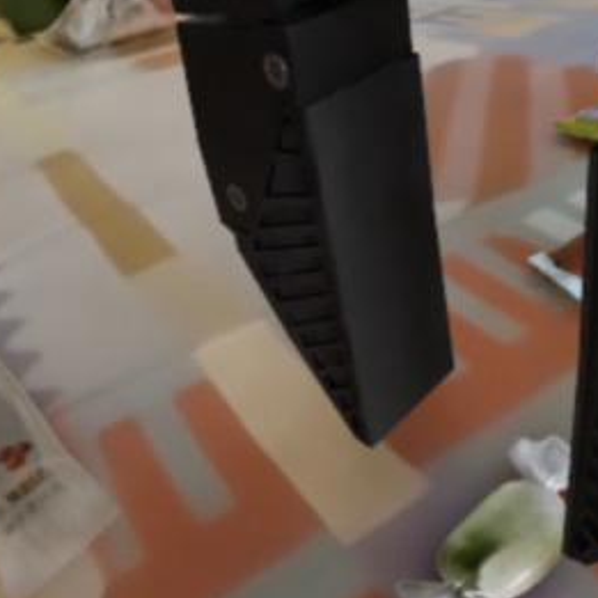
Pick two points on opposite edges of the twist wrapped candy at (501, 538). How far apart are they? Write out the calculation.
Physical size ≈ 1.9 cm
Opposite edges: (470, 513), (545, 574)
Size in pixels = √((545 − 470)² + (574 − 513)²) = 97 px
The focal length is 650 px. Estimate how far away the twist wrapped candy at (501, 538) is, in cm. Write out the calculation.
Depth = focal length × physical size ÷ size in pixels = 650 × 1.9 ÷ 97 = 12.7 cm
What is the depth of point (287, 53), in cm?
8.2
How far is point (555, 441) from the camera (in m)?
0.15
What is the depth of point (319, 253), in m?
0.10
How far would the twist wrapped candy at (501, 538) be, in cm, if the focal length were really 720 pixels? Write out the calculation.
Depth = focal length × physical size ÷ size in pixels = 720 × 1.9 ÷ 97 = 14.1 cm
